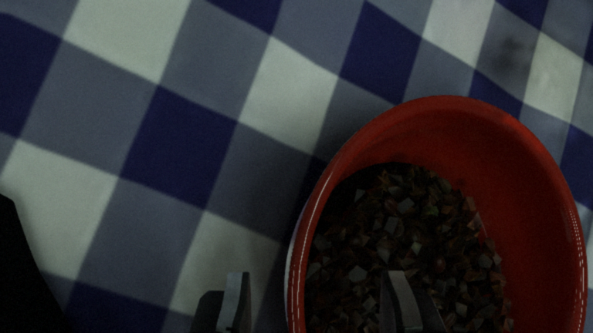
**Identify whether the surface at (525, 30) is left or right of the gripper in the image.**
Right

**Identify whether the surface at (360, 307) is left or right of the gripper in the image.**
Right

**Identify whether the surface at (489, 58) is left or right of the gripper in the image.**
Right

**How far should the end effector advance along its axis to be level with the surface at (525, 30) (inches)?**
About 8.1 inches

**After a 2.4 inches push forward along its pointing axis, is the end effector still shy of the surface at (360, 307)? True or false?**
True

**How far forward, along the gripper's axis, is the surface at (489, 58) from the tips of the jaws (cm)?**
About 18.6 centimeters

